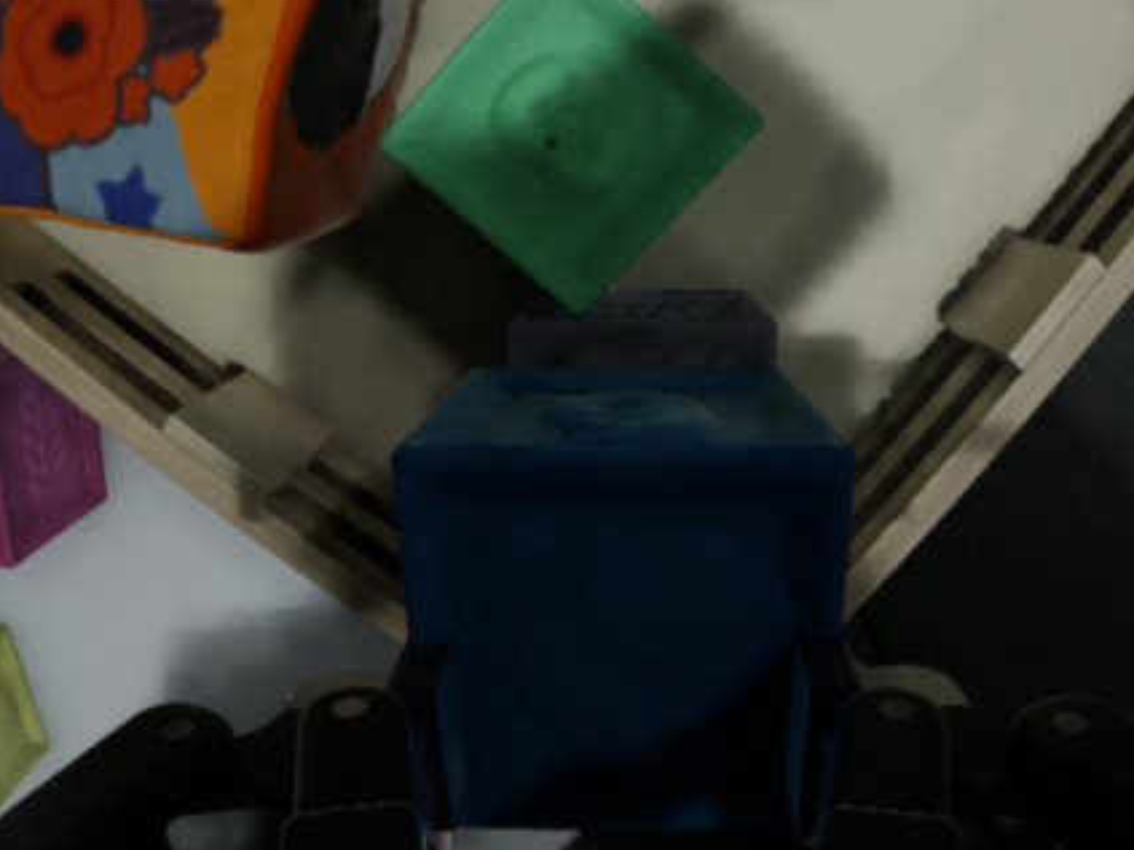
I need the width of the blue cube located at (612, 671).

5.3cm

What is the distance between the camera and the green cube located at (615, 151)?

16.6cm

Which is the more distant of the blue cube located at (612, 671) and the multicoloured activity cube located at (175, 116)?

The multicoloured activity cube

